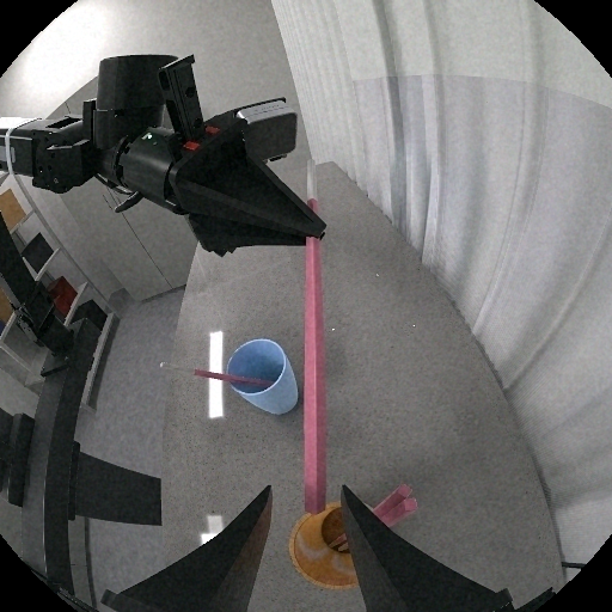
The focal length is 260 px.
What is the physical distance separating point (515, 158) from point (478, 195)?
4.53 inches

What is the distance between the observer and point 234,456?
0.334 metres

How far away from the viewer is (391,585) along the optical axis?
0.124ft

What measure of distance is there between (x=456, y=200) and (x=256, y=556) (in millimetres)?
505

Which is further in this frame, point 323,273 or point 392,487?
point 323,273

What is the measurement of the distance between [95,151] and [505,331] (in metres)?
0.557

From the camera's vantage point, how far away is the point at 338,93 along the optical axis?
664mm

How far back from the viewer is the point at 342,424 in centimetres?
33.8

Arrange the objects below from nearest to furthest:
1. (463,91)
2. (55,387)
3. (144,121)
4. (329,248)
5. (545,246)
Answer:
(144,121) < (545,246) < (463,91) < (55,387) < (329,248)

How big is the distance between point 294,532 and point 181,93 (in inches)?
11.80

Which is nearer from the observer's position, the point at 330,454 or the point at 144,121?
the point at 144,121

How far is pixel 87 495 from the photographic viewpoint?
0.329m

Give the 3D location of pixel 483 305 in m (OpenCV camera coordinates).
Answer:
(0.285, -0.001, 0.356)

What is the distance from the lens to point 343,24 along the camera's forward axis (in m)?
0.377

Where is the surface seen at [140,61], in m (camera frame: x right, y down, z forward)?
(-0.110, -0.162, 0.094)

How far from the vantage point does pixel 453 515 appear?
216 mm

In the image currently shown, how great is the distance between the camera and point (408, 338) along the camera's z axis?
1.326 feet
